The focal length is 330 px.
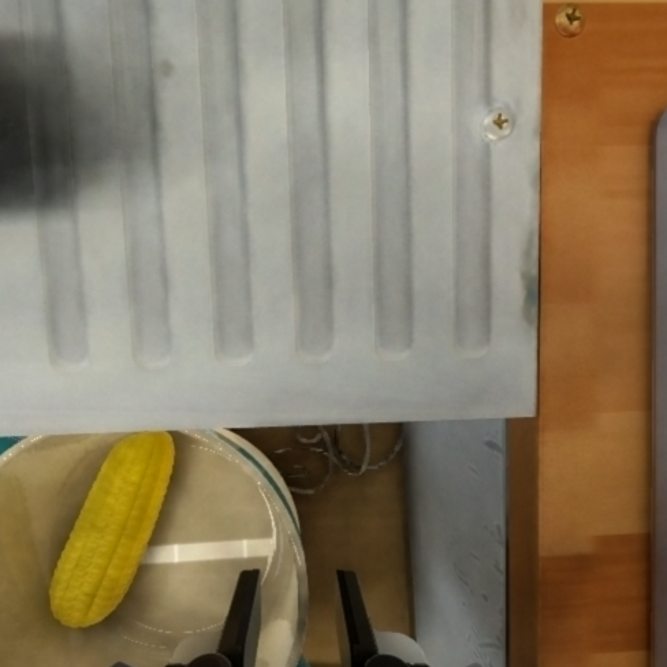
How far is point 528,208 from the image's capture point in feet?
0.294

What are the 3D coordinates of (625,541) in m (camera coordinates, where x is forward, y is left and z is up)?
(0.079, -0.071, -0.053)

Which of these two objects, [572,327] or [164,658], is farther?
[164,658]

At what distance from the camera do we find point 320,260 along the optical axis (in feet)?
0.266

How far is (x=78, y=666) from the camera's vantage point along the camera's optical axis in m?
0.098

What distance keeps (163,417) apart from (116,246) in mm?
39

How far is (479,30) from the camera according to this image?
9.5cm

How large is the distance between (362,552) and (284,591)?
43 millimetres

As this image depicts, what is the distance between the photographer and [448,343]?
0.267 ft

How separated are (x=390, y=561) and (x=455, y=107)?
173mm

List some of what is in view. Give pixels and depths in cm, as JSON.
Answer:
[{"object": "curled wire", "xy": [366, 436], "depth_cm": 15.7}, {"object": "yellow toy corn", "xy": [100, 526], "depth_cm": 10.9}]

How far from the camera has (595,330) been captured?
87mm

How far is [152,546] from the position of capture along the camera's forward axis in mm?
133

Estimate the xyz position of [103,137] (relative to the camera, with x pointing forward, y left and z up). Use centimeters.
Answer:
(7.8, 5.1, 3.9)

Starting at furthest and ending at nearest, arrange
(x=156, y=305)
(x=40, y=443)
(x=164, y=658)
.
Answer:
(x=164, y=658) → (x=40, y=443) → (x=156, y=305)

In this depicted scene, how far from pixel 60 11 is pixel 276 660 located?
18.6 centimetres

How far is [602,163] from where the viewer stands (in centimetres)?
9.4
